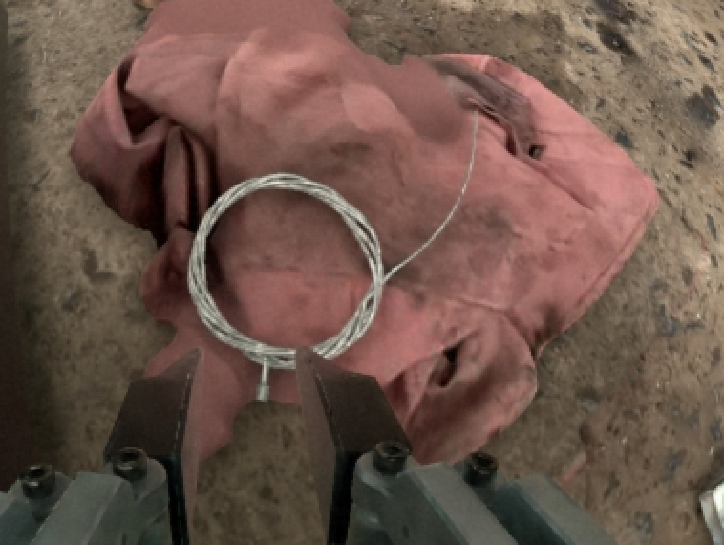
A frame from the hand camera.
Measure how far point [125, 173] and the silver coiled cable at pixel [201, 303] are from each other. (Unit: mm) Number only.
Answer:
80
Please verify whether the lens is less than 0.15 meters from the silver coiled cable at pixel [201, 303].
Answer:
no
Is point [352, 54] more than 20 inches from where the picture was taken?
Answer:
no
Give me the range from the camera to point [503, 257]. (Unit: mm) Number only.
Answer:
245
